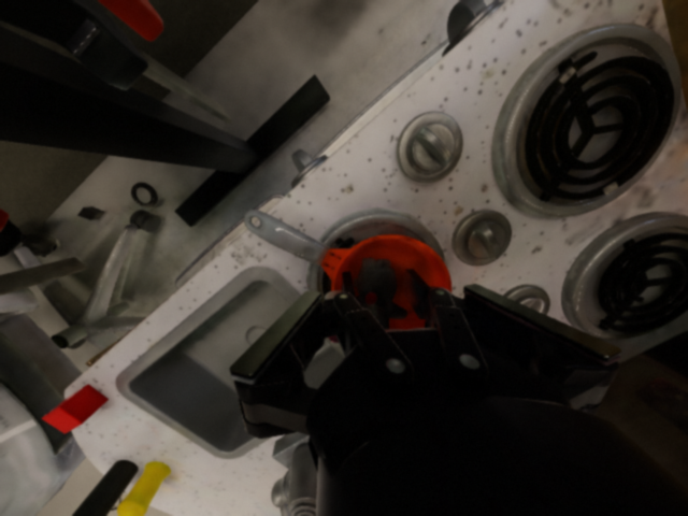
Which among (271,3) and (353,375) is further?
(271,3)

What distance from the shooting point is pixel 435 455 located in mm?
35

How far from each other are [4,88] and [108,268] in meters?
0.674

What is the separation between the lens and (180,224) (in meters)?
0.757

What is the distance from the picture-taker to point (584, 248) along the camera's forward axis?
20.9 centimetres

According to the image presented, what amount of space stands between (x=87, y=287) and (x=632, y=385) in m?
1.427

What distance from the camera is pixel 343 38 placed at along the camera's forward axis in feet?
1.973

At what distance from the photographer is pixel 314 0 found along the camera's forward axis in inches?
22.66

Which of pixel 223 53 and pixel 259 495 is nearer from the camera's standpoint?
pixel 259 495

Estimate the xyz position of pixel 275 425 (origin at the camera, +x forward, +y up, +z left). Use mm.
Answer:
(75, -58, 24)

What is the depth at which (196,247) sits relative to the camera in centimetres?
78.5

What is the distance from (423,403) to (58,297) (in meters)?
1.082

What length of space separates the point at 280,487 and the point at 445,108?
1.379 feet

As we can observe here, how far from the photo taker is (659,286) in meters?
0.215

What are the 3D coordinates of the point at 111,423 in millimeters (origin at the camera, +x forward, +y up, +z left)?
(273, -208, 294)

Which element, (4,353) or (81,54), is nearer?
(81,54)

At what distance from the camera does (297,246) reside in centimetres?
15.7
